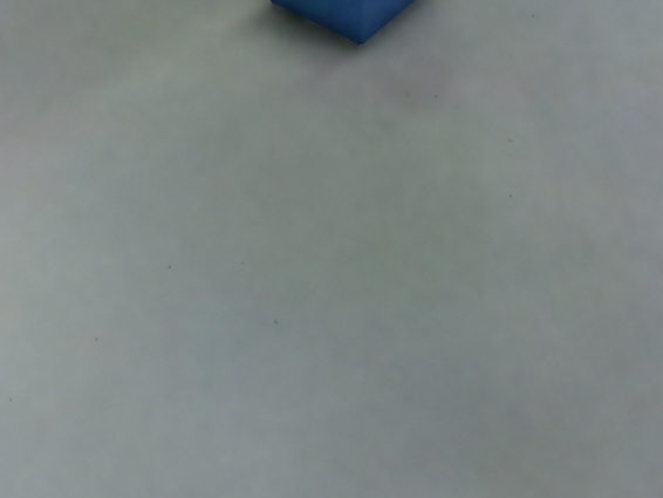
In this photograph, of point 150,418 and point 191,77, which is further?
point 191,77

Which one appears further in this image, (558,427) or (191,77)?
(191,77)

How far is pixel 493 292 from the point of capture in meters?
0.288

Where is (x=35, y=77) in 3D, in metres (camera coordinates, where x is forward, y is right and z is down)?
(0.335, -0.071, -0.041)

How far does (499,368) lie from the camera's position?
274 mm

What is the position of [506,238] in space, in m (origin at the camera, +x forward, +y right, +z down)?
(0.298, 0.037, -0.002)

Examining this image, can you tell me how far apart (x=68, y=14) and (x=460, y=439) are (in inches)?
6.22

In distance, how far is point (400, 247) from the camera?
0.296 meters

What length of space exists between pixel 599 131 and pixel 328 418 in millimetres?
101

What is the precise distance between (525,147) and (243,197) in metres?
0.065

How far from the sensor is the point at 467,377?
0.273 meters

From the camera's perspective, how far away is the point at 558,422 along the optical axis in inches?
10.46

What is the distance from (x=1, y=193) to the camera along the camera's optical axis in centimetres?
30.8

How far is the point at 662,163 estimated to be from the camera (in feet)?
1.028

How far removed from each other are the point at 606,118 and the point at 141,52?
113 mm

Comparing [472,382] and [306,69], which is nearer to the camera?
[472,382]

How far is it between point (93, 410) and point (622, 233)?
0.117m

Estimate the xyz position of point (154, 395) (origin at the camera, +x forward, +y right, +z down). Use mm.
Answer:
(271, -34, 28)

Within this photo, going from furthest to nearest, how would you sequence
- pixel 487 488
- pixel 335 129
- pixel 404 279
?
pixel 335 129, pixel 404 279, pixel 487 488

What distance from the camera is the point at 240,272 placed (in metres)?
0.292

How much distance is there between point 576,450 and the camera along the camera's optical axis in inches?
10.28

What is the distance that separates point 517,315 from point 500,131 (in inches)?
2.16

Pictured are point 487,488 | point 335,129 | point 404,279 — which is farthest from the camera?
point 335,129
